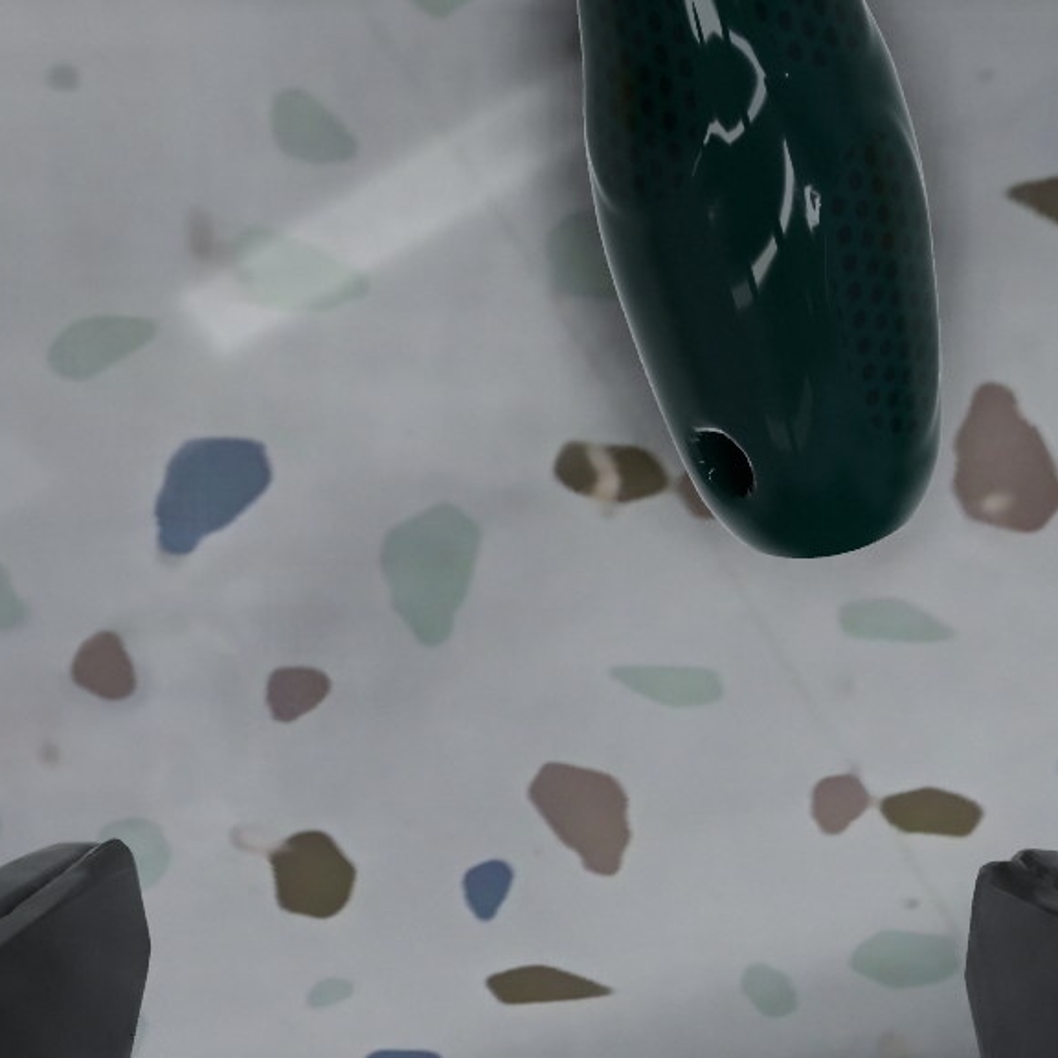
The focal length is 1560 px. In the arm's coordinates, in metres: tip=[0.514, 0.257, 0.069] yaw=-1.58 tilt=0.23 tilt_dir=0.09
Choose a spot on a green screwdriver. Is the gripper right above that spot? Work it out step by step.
Green screwdriver: pixel (761, 322)
Where the gripper would land: (586, 323)
Offset right in the image ≈ 0.017 m
Offset up in the image ≈ 0.012 m
Image right, in the arm's axes = (cos(yaw), sin(yaw)) = (cos(-1.58), sin(-1.58)) = (-0.009, -1.000)
Image up, in the arm's axes = (-sin(yaw), cos(yaw)) = (1.000, -0.009)
Move = offset right × image right + offset up × image up = 0.017 × (-0.009, -1.000) + 0.012 × (1.000, -0.009) = (0.012, -0.017) m
Target = tip + move = (0.514, 0.257) + (0.012, -0.017) = (0.526, 0.240) m
Length of the move = √(0.012² + (-0.017)²) = 0.021 m
Lined up (within 0.02 m)? 0.021 ≥ 0.02, so no
